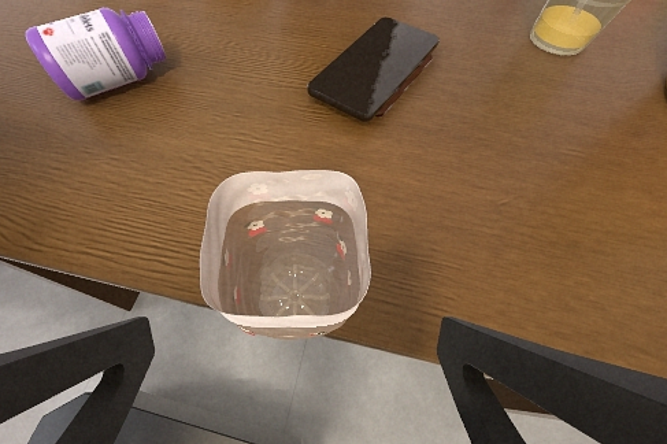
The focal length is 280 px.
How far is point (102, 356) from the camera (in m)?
0.069
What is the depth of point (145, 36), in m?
0.264
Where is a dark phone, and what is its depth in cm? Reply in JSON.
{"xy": [365, 70], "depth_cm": 28.2}
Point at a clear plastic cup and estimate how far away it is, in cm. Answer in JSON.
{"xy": [303, 225], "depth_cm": 16.6}
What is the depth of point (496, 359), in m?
0.064
